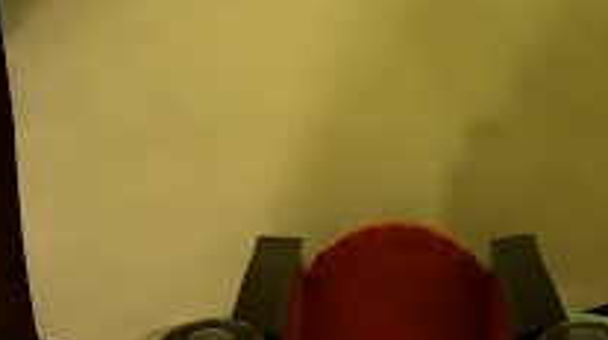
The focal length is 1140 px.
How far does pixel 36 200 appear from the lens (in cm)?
22.0

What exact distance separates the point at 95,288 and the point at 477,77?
84mm

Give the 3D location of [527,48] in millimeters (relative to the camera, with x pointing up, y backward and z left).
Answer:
(24, -226, -45)

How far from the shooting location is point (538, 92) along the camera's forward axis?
224 millimetres

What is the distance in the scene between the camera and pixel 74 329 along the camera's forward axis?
214 mm

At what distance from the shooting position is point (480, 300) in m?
0.168

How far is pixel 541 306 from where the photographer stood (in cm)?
14.1

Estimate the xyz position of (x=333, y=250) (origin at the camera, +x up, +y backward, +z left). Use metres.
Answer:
(-0.012, -0.168, -0.004)

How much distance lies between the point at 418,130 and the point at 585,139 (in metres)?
0.033

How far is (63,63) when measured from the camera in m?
0.226

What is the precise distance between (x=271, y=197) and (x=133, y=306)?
0.107 feet

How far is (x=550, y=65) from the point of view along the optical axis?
0.737 feet

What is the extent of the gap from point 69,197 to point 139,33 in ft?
0.115

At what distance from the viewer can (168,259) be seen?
0.713ft

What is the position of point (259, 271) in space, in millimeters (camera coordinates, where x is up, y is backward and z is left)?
(-14, -155, 6)

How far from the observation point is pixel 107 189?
220mm
